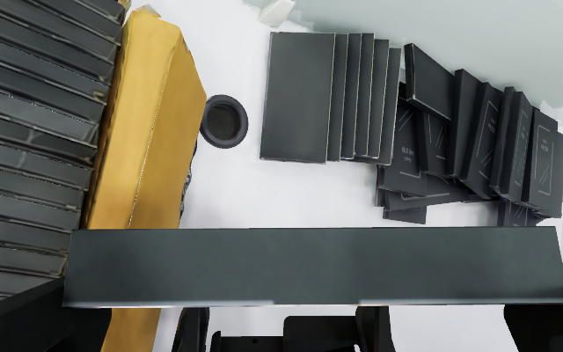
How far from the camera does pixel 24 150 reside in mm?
243

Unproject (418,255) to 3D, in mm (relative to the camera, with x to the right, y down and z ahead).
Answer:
(25, 15, 72)

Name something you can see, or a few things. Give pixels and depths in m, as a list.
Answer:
- heaped black box (521, 145): 0.695 m

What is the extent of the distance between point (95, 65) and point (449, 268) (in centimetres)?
26.8

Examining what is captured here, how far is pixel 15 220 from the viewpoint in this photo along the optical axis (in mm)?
241

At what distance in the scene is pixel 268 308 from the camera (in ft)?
1.818

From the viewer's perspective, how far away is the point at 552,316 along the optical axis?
7.4cm

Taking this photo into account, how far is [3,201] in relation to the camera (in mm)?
238

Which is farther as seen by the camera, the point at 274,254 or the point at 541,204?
the point at 541,204

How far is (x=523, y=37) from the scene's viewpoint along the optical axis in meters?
0.532

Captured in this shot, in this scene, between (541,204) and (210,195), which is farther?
(541,204)

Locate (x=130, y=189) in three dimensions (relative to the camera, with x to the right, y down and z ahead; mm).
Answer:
(-105, 10, 269)

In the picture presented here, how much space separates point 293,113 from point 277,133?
3.6 centimetres

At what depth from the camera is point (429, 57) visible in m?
0.627

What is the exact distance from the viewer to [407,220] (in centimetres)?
67.9

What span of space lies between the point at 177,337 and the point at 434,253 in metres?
0.225

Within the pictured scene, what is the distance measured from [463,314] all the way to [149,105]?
0.753 meters

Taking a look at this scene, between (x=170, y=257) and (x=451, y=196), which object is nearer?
(x=170, y=257)
